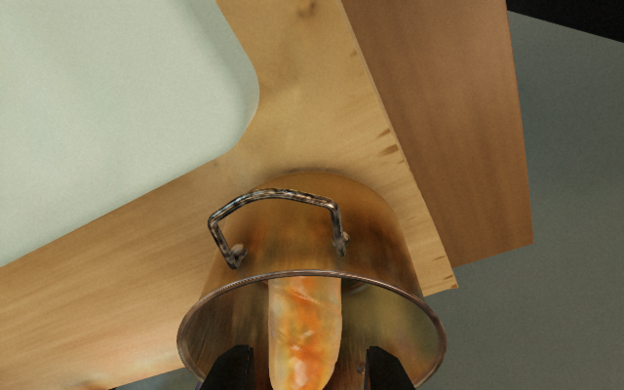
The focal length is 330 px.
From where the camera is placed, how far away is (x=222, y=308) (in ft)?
0.512

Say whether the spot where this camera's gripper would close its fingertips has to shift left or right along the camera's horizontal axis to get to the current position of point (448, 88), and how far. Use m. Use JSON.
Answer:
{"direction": "right", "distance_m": 0.058}

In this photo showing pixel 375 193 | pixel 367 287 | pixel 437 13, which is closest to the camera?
pixel 437 13

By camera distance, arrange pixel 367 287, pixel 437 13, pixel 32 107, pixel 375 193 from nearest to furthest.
pixel 32 107 < pixel 437 13 < pixel 375 193 < pixel 367 287

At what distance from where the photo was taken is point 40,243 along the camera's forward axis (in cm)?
6.2

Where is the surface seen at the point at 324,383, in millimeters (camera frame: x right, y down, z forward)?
(5, 84, 146)

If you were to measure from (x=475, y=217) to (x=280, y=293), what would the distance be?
4.53 inches

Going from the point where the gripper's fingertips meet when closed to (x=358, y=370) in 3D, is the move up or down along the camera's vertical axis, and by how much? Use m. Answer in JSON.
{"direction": "down", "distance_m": 0.020}

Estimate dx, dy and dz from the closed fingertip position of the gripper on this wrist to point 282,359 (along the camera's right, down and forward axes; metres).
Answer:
(-0.012, 0.005, 0.015)

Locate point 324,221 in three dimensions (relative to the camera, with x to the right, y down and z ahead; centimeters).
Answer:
(0.4, 0.9, 11.6)

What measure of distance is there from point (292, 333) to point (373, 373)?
0.129ft

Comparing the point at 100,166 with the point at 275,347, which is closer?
the point at 100,166

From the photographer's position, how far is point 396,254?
0.118 metres

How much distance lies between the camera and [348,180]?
0.141m

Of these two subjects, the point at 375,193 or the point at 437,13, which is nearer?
the point at 437,13

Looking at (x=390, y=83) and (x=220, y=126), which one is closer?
(x=220, y=126)

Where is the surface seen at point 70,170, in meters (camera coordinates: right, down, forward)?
(-0.038, -0.004, 0.052)

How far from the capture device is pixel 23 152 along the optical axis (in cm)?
5.0

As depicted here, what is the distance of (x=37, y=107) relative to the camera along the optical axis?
0.150ft

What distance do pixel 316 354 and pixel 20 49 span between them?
0.140 m

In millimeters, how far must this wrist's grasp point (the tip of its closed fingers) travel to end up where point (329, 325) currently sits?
22

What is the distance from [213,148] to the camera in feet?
0.161

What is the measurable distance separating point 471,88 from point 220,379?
0.145 metres

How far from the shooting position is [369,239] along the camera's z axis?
115mm

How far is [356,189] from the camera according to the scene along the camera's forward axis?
0.138 metres

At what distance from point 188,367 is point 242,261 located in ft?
0.173

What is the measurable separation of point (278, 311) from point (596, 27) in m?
0.300
